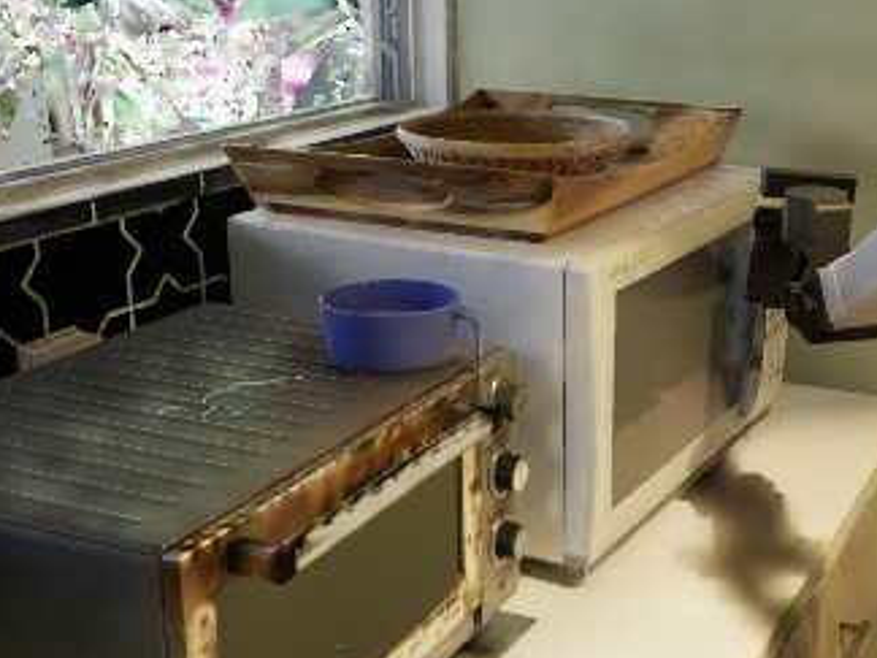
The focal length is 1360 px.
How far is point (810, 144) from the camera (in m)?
1.690
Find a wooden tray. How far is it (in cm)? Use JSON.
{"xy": [355, 188], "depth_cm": 142.2}
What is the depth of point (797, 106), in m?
1.684
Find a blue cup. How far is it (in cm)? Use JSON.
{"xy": [358, 342], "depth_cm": 100.8}
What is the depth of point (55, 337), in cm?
123.0
